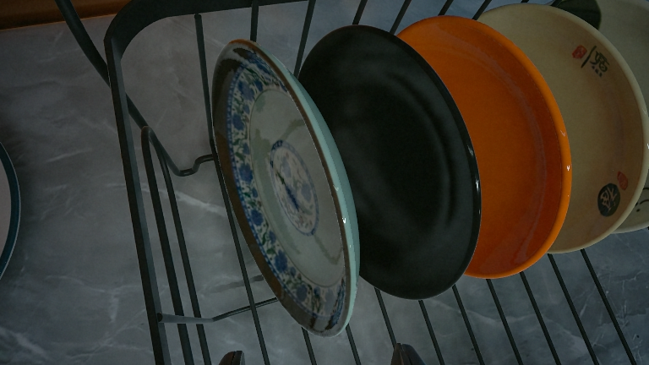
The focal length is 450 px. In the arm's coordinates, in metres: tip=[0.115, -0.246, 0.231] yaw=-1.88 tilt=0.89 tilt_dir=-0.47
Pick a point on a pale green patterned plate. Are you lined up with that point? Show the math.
Pale green patterned plate: at (311, 280)
Going straight down, the gripper lands at: (264, 352)
Error right in the picture ~ 0.023 m
Error up in the picture ~ 0.037 m
Picture right, in the arm's axes = (cos(yaw), sin(yaw)) = (cos(-1.88), sin(-1.88)) = (-0.304, -0.953)
Picture up, in the arm's axes = (-sin(yaw), cos(yaw)) = (0.953, -0.304)
Move = error right * picture right + error up * picture up = 0.023 * (-0.304, -0.953) + 0.037 * (0.953, -0.304) = (0.028, -0.033) m
Goal = tip + move = (0.115, -0.246) + (0.028, -0.033) = (0.143, -0.279) m
Length of the move = sqrt(0.028**2 + (-0.033)**2) = 0.043 m
Lined up (within 0.02 m)? 0.043 >= 0.02, so no
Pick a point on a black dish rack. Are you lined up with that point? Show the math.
Black dish rack: at (114, 41)
Going straight down, the gripper lands at: (264, 352)
Error right in the picture ~ -0.064 m
Error up in the picture ~ 0.112 m
Picture right, in the arm's axes = (cos(yaw), sin(yaw)) = (cos(-1.88), sin(-1.88)) = (-0.304, -0.953)
Picture up, in the arm's axes = (-sin(yaw), cos(yaw)) = (0.953, -0.304)
Move = error right * picture right + error up * picture up = -0.064 * (-0.304, -0.953) + 0.112 * (0.953, -0.304) = (0.126, 0.027) m
Goal = tip + move = (0.115, -0.246) + (0.126, 0.027) = (0.241, -0.219) m
Length of the move = sqrt(0.126**2 + 0.027**2) = 0.129 m
Lined up (within 0.02 m)? 0.129 >= 0.02, so no
